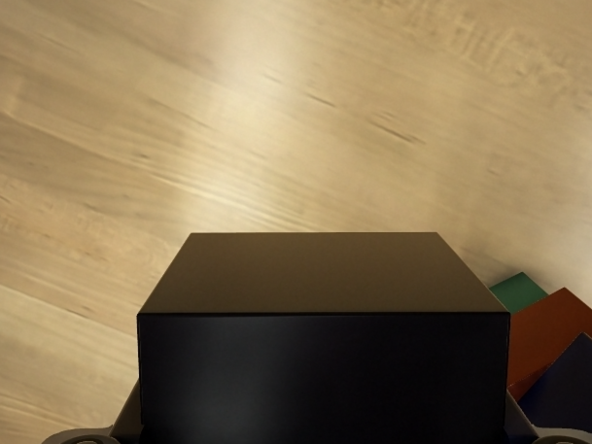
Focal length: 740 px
The range from the camera to the point at (496, 43) is 338 millimeters.
The distance between the lens and the point at (337, 99) is 342 millimeters.
The point at (63, 389) has a depth from the camera of 371 millimeters.
The distance between the camera and the point at (367, 377) comes out to 131 millimeters.
Of the point at (429, 234) and the point at (247, 387), the shallower in depth is the point at (247, 387).
The z-distance from the camera to the point at (394, 230) is 357 millimeters.
The actual distance between the point at (429, 234) and the point at (247, 387) is close to 79 millimeters.
